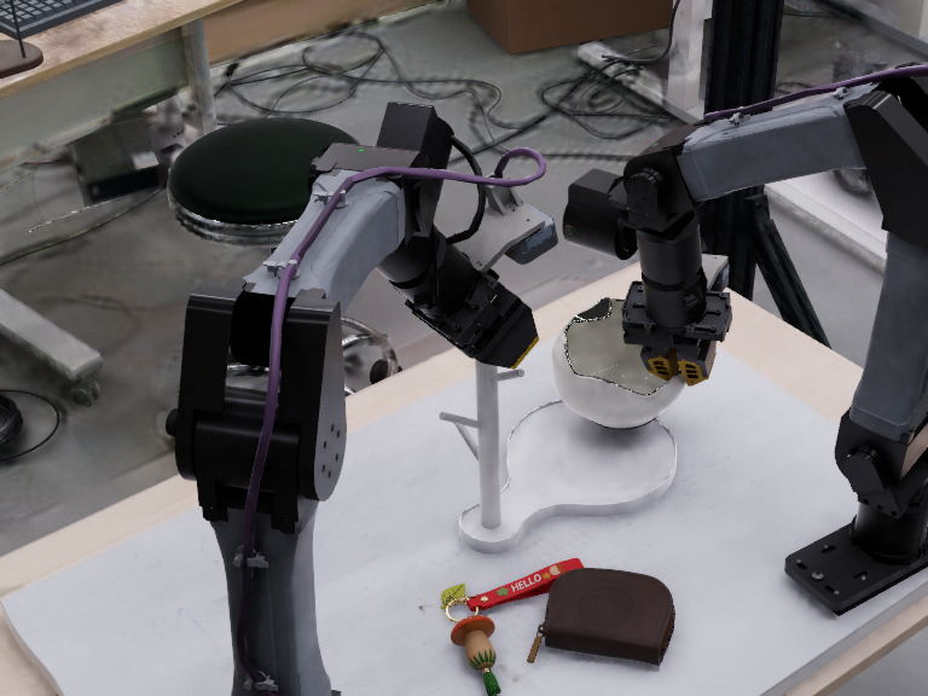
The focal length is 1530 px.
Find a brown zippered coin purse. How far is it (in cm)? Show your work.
Position in the image: (573, 604)
Endpoints: (545, 615), (675, 617)
Apparent size = √((675 − 545)² + (617 − 615)²) = 130 px
Actual size ≈ 11.3 cm
Distance = focal length × actual size ÷ apparent size = 1530 × 11.3 ÷ 130 = 133.0 cm
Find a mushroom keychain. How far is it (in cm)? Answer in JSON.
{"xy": [482, 627], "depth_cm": 131.7}
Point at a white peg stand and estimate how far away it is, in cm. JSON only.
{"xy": [540, 444], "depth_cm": 153.8}
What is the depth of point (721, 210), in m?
2.564
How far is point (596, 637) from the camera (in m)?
1.309
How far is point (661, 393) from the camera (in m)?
1.477
